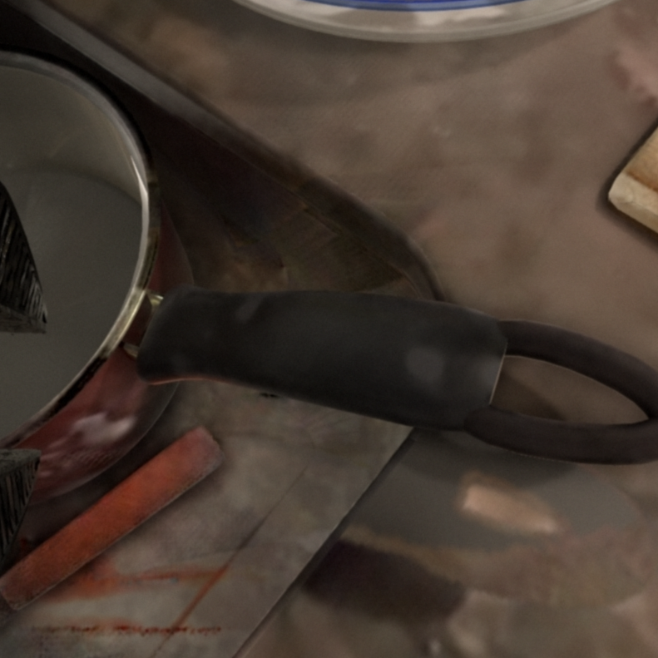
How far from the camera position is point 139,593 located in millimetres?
320

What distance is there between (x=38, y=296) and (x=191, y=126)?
133 millimetres

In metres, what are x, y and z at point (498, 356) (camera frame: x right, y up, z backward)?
(0.041, -0.007, -0.183)

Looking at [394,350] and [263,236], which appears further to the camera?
[263,236]

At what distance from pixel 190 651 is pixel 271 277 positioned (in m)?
0.168

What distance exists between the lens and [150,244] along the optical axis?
27.0 centimetres

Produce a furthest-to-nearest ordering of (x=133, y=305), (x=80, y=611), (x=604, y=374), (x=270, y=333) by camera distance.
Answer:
(x=80, y=611) → (x=133, y=305) → (x=270, y=333) → (x=604, y=374)

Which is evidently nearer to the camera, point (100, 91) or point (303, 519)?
point (100, 91)

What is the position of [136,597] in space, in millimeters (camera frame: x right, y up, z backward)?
(-82, -114, -320)

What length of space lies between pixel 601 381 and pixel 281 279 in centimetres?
20.3

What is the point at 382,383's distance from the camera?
191mm

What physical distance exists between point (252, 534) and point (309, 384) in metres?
0.145

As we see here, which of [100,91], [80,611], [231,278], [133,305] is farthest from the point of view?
[231,278]

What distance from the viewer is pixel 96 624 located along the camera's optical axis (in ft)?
1.041

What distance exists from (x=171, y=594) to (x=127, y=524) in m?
0.035

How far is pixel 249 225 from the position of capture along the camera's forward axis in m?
0.344

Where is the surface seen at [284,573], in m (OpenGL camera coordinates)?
(-0.019, -0.103, -0.318)

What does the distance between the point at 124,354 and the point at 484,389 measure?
0.145 metres

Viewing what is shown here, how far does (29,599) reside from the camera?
316mm

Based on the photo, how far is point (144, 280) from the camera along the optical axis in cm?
26.4

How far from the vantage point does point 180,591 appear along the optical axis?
319 mm

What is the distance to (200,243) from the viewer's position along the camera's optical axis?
37.8 cm

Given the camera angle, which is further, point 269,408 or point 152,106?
point 269,408
